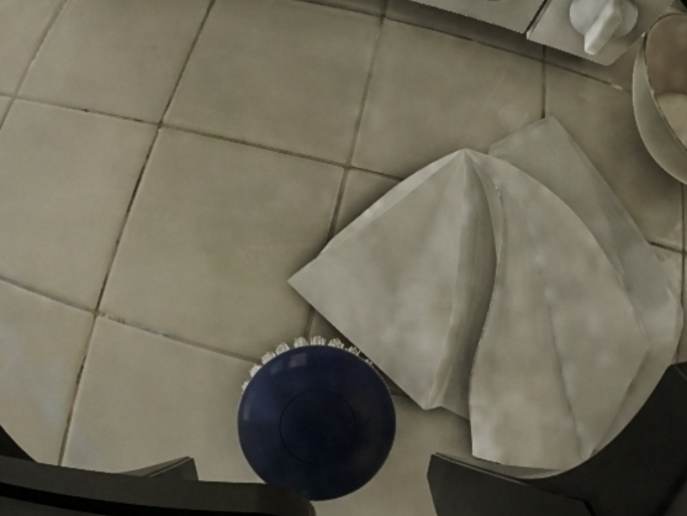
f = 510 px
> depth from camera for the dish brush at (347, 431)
roughly 168 millimetres
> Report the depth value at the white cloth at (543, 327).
roughly 251 millimetres
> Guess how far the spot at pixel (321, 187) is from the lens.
roughly 272 millimetres
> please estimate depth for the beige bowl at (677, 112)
roughly 287 millimetres
